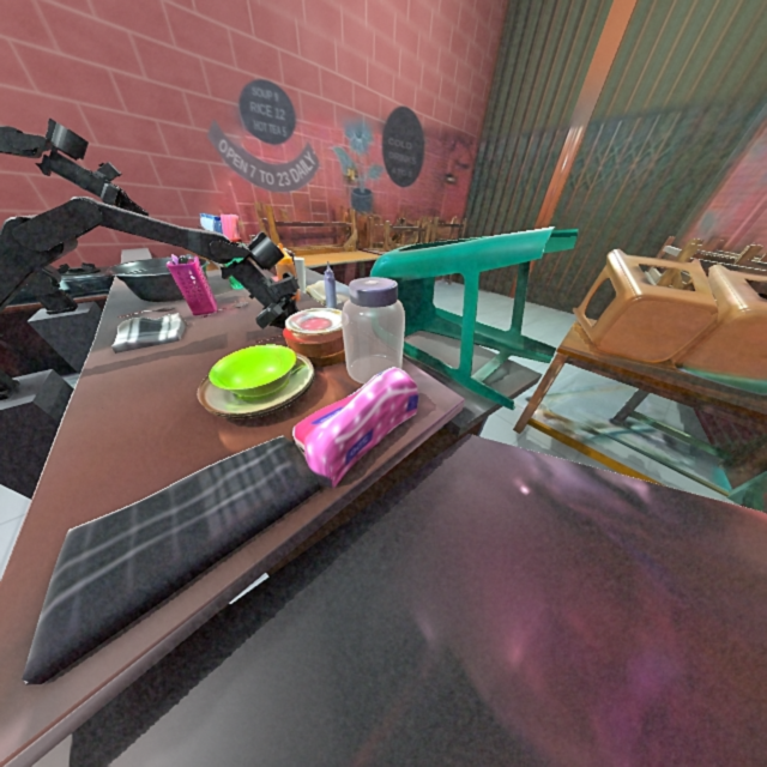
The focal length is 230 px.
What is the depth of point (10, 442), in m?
0.458
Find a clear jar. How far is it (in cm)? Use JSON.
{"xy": [370, 332], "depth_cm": 41.2}
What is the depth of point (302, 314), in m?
0.577
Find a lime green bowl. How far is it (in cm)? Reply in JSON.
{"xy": [278, 364], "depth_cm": 49.1}
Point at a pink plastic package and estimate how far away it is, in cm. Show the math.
Location: (375, 405)
Edge pixels: (306, 462), (413, 382)
Span in the image = sqrt((413 - 306)**2 + (462 - 382)**2) = 134 px
Actual span ~ 19.8 cm
Depth = focal length * actual span / span in the image = 230 * 19.8 / 134 = 34.0 cm
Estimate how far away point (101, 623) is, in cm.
19.7
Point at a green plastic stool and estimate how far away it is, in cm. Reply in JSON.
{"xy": [415, 294], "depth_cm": 84.7}
